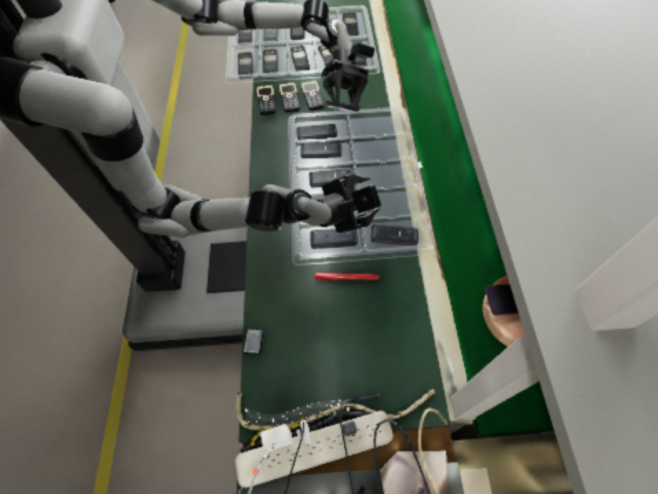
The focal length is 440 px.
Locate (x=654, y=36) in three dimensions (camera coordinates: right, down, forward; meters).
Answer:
(0.429, -0.278, 0.557)

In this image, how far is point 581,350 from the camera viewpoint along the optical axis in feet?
1.190

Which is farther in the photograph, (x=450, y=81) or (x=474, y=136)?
(x=450, y=81)

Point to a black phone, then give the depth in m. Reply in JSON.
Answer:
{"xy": [314, 153], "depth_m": 1.127}

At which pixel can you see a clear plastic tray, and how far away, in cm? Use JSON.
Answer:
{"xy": [380, 147], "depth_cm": 114.9}

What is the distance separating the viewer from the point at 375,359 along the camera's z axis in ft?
2.896

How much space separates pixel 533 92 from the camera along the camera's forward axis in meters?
0.511

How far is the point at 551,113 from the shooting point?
494mm

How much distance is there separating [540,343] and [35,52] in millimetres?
820

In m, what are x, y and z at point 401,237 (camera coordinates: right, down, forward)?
(0.167, -0.023, 0.998)

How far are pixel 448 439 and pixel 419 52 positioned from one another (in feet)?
3.624

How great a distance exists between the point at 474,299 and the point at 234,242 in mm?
961

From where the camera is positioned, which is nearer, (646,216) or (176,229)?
(646,216)

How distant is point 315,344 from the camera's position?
2.955ft

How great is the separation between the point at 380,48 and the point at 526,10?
82.5cm

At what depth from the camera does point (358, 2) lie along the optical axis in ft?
4.843

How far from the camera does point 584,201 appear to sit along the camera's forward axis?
434 mm

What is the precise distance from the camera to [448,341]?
35.28 inches

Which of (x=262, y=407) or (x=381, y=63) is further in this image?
(x=381, y=63)
